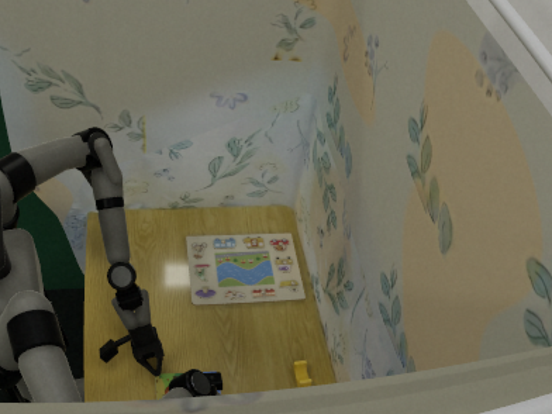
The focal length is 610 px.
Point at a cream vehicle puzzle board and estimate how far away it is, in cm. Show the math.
Location: (249, 272)
Opposite edges: (188, 271), (298, 266)
Apparent span = √((298 - 188)² + (271 - 266)²) = 110 px
Actual span ≈ 29.6 cm
Distance = focal length · actual span / apparent span = 610 · 29.6 / 110 = 164.1 cm
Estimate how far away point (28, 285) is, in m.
0.966
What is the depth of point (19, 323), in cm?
82.4
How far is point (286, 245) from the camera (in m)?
1.676
